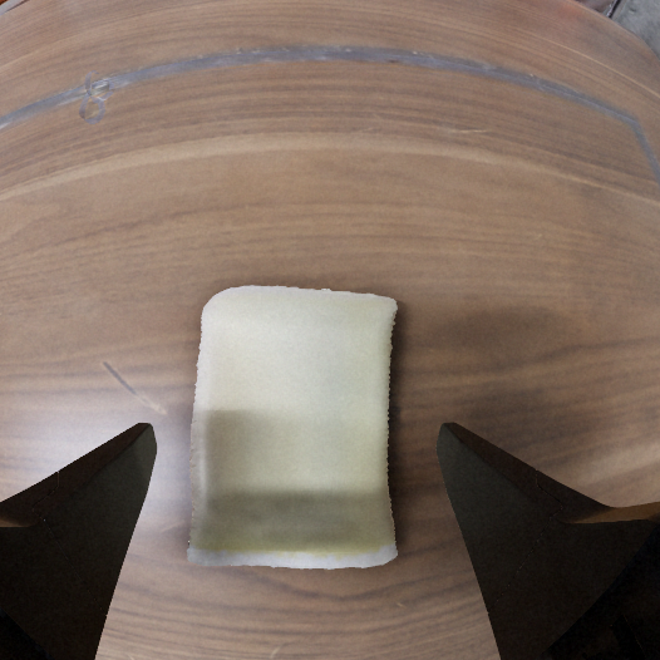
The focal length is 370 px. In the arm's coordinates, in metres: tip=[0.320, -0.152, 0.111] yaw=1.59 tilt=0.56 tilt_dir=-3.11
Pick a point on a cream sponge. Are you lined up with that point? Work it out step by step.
Cream sponge: pixel (270, 434)
Going straight down, the gripper lands at: (296, 436)
Error right in the picture ≈ -0.009 m
Error up in the picture ≈ 0.000 m
Picture right, in the arm's axes = (cos(yaw), sin(yaw)) = (cos(1.59), sin(1.59)) = (-0.019, 1.000)
Picture up, in the arm's axes = (-sin(yaw), cos(yaw)) = (-1.000, -0.019)
Move = error right × picture right + error up × picture up = -0.009 × (-0.019, 1.000) + 0.000 × (-1.000, -0.019) = (0.000, -0.009) m
New position = tip + move = (0.320, -0.152) + (0.000, -0.009) = (0.320, -0.161) m
Length of the move = √(0.000² + (-0.009)²) = 0.009 m
Lined up (within 0.02 m)? 0.009 < 0.02, so yes
